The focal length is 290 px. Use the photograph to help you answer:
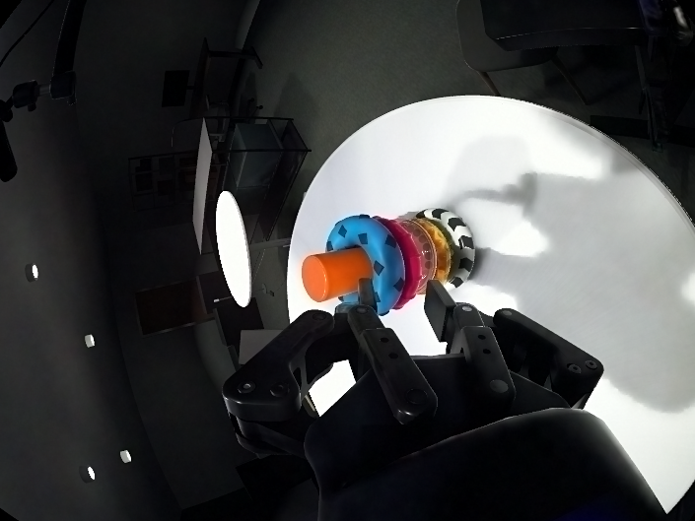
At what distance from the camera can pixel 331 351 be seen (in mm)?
118

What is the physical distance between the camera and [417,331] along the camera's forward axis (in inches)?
16.44

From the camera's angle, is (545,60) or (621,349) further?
(545,60)

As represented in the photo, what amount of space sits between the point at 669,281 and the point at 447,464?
0.294 meters

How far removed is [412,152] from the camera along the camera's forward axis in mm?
364

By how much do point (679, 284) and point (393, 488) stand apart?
30.4 centimetres

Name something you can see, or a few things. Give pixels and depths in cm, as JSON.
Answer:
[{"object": "blue ring", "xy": [347, 231], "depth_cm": 25.7}]

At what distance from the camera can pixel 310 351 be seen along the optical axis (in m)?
0.117

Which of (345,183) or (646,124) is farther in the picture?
(646,124)

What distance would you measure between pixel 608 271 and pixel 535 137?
14.9cm

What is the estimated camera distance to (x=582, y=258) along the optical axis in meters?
0.219

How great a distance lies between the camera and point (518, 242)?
0.274 m

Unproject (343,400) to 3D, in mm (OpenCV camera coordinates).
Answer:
(-1, 40, 77)

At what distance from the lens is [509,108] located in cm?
24.6

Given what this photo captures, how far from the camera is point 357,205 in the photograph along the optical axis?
47.5cm

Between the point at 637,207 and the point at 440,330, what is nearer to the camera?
the point at 440,330

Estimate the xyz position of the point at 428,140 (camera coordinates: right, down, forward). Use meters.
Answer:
(0.102, -0.153, 0.340)

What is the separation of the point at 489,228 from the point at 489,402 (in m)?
0.273
